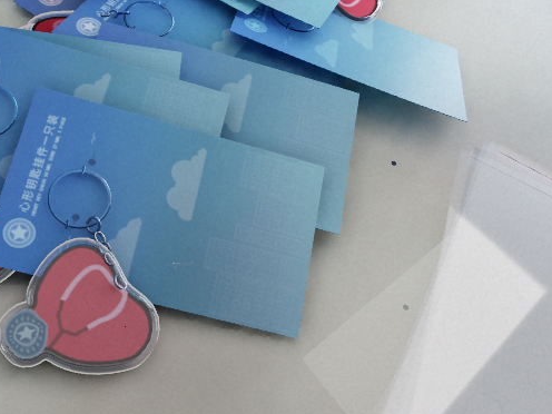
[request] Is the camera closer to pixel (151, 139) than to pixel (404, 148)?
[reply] yep
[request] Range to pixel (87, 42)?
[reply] around 32.5cm
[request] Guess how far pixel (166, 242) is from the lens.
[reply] around 28.8cm
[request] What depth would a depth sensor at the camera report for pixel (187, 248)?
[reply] around 29.0cm
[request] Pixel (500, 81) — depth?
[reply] around 42.8cm
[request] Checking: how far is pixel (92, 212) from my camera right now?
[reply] around 28.3cm
